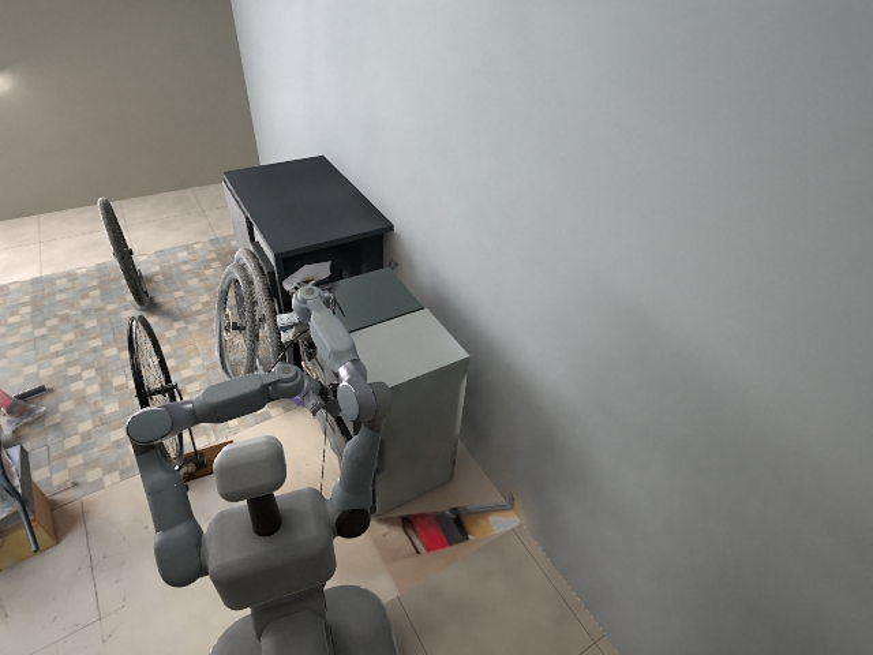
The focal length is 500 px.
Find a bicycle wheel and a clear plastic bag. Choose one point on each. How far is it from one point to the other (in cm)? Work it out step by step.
Bicycle wheel: at (145, 395), depth: about 173.7 cm
Clear plastic bag: at (15, 410), depth: about 241.8 cm
Gap across the image: about 102.7 cm
Depth gap = 241.8 - 173.7 = 68.1 cm
Total distance = sqrt(gap across the image^2 + depth gap^2) = sqrt(102.7^2 + 68.1^2) = 123.2 cm
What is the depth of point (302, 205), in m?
2.484
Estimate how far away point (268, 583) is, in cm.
126.4
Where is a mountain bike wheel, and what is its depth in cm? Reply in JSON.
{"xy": [251, 345], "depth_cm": 229.1}
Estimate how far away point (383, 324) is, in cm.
190.4
